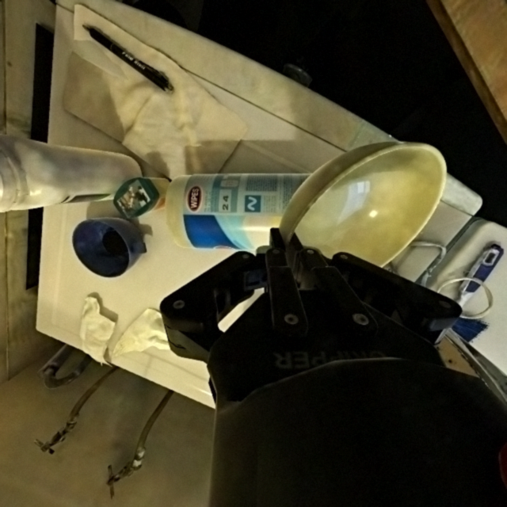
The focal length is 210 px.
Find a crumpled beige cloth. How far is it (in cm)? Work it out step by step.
Position in the image: (169, 131)
Opposite edges: (71, 54), (228, 157)
Size in pixels = √((228 − 71)² + (157 − 54)²) = 188 px
Real size ≈ 27.3 cm
Distance = focal length × real size ÷ size in pixels = 210 × 27.3 ÷ 188 = 30.5 cm
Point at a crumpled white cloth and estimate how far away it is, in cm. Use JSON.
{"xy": [150, 322], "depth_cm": 44.2}
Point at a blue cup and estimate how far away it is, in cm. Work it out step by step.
Position in the image: (88, 237)
Opposite edges: (80, 262), (134, 226)
Size in pixels = √((134 − 80)² + (262 − 226)²) = 65 px
Real size ≈ 11.3 cm
Distance = focal length × real size ÷ size in pixels = 210 × 11.3 ÷ 65 = 36.5 cm
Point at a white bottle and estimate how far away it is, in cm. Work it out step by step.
Position in the image: (81, 171)
Opposite edges: (13, 173), (141, 173)
Size in pixels = 141 − 13 = 128 px
Real size ≈ 16.0 cm
Distance = focal length × real size ÷ size in pixels = 210 × 16.0 ÷ 128 = 26.2 cm
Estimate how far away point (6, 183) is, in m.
0.197
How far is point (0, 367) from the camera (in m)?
0.600
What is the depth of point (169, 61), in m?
0.295
